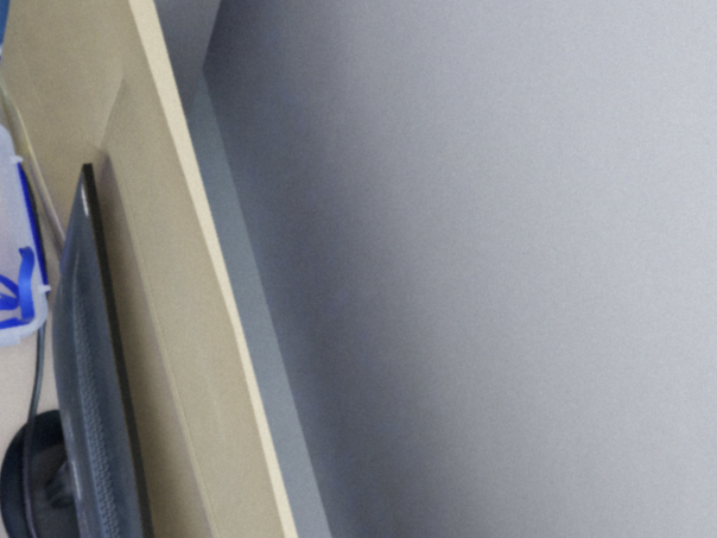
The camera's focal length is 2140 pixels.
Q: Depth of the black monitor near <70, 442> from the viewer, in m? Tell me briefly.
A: The black monitor near <70, 442> sits about 2.19 m away.
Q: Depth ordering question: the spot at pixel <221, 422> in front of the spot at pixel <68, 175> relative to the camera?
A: Yes
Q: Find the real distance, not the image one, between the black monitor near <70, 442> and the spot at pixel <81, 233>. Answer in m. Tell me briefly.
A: Approximately 0.22 m.
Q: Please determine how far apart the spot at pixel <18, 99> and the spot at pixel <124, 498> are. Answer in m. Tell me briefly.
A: roughly 0.55 m
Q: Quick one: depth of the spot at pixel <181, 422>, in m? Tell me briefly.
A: 2.03 m, roughly.
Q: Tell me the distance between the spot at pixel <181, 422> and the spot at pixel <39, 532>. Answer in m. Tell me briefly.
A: I get 0.38 m.
